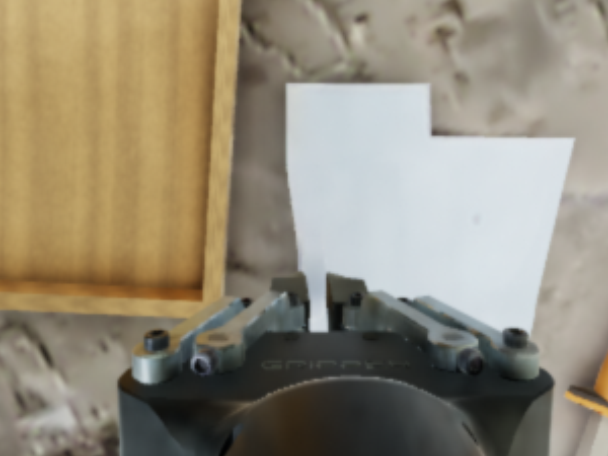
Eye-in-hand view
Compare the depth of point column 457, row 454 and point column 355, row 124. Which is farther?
Point column 355, row 124, I'd say.
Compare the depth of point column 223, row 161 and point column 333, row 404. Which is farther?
Point column 223, row 161, I'd say.
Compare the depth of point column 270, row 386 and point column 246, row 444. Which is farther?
Point column 270, row 386, I'd say.
